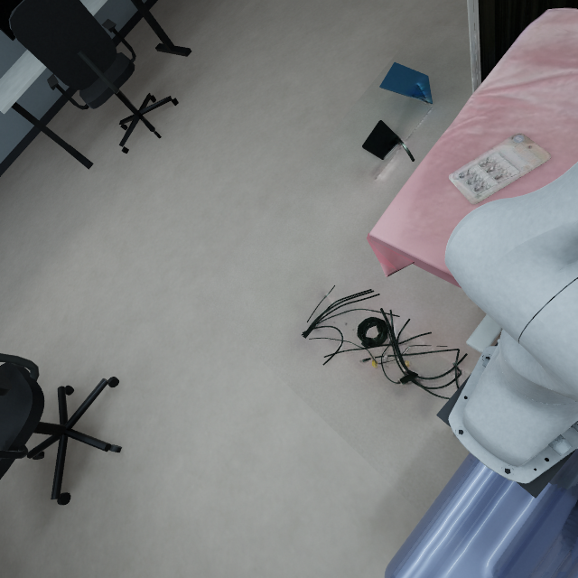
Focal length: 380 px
Is it the black square slab located at (377, 140) or the blister pack located at (509, 166) that's farther from the camera?
The black square slab.

Who is nearer to the camera, the spot at pixel (454, 423) or the spot at pixel (522, 243)?
The spot at pixel (522, 243).

Is the spot at pixel (565, 412) more than 30 centimetres from where the picture was taken? True or false?
True.

